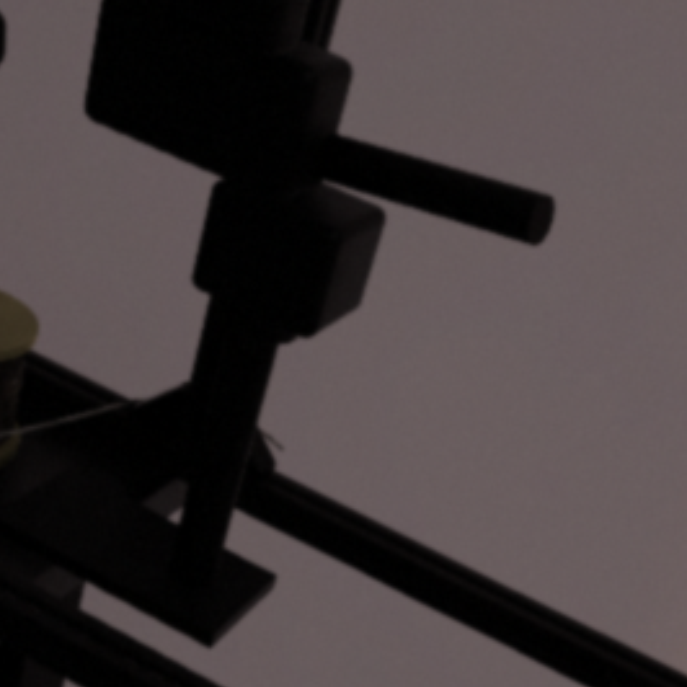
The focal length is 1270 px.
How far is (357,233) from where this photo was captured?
47.9cm

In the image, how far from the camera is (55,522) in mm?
582

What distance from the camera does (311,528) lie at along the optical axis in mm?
639

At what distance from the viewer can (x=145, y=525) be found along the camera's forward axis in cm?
59.9

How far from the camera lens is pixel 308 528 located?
0.64 meters

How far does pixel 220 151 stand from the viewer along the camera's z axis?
472 mm

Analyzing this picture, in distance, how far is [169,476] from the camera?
66.0 cm
